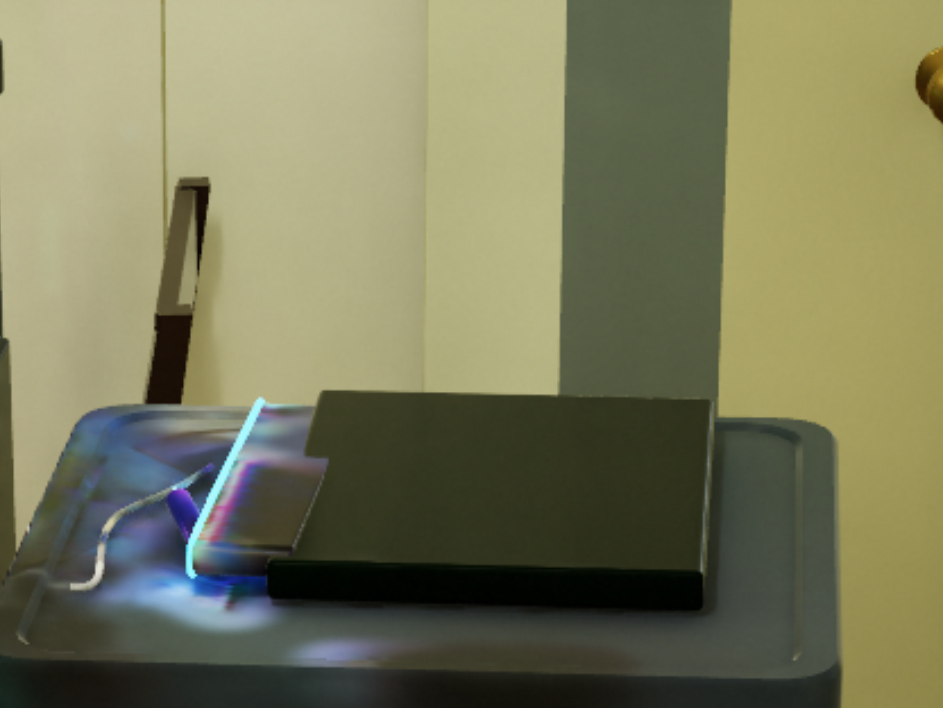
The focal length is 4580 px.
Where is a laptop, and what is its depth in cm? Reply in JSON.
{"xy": [629, 536], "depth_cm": 238.2}
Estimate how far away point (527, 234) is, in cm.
369.0
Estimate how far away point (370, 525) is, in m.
2.40
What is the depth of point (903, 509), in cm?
380.6
